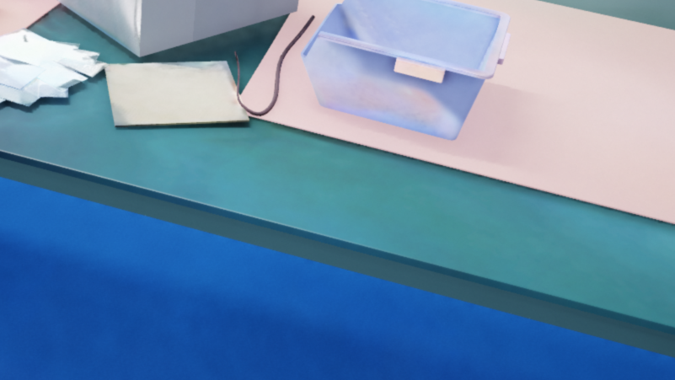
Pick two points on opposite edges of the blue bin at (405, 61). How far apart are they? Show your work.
Actual size ≈ 13.4 cm
Edge pixels: (314, 33), (486, 79)
Apparent size = √((486 - 314)² + (79 - 33)²) = 178 px
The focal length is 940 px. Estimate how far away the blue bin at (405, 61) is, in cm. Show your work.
Distance = focal length × actual size / apparent size = 940 × 13.4 / 178 = 70.8 cm
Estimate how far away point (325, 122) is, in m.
0.744
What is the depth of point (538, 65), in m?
0.865
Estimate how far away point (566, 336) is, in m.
1.789
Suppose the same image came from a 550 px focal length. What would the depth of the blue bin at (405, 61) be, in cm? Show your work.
Distance = focal length × actual size / apparent size = 550 × 13.4 / 178 = 41.4 cm
